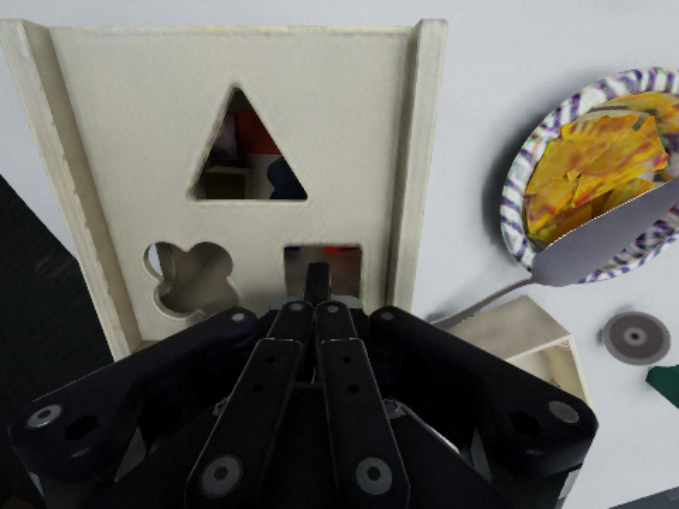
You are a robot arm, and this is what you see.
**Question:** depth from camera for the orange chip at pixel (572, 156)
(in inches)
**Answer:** 8.4in.

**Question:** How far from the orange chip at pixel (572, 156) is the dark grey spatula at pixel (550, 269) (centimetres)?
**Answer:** 8.4cm.

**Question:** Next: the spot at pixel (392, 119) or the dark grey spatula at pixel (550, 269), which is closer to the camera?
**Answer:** The spot at pixel (392, 119).

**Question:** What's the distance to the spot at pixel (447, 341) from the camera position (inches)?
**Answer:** 3.5in.

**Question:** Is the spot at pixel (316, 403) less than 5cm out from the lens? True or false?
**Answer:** False.

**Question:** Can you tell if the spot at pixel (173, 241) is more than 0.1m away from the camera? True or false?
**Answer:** True.

